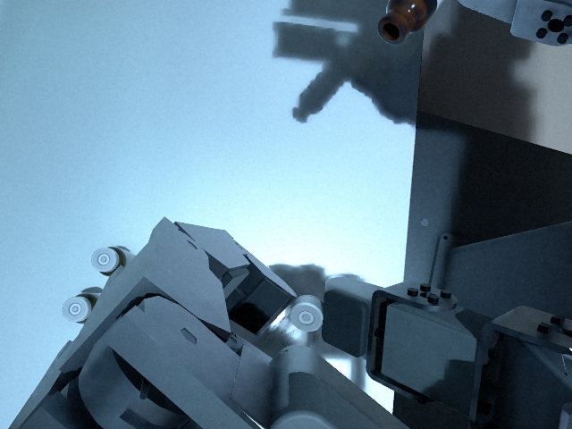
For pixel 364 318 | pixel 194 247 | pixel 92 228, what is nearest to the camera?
pixel 194 247

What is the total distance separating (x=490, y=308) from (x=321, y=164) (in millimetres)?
358

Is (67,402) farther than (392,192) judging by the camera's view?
No

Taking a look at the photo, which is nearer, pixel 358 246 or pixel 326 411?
pixel 326 411

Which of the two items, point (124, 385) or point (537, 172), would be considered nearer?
point (124, 385)

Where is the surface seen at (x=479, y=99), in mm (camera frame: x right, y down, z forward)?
(503, -299, 1282)

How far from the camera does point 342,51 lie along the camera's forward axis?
0.379 meters

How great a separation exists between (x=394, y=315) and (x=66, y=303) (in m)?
0.186

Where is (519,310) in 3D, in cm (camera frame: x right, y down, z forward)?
(7.5, 3.1, 15.8)

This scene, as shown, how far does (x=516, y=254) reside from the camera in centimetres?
57.3

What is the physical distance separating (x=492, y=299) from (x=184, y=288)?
572 mm

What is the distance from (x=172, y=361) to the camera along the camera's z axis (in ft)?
0.246

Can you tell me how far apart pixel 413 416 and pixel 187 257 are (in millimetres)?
710

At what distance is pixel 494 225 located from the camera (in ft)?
2.619

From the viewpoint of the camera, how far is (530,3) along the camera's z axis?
0.195 m

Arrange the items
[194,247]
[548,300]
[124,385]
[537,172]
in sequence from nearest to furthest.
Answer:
[124,385], [194,247], [548,300], [537,172]

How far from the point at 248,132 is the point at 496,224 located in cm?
57.7

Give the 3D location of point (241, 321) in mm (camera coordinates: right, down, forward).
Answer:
(-17, 42, 194)

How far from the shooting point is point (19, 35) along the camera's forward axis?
35.7cm

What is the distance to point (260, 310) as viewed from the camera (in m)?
0.196

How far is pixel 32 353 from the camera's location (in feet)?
1.058

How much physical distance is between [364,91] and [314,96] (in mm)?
39

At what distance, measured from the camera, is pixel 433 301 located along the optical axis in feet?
0.551
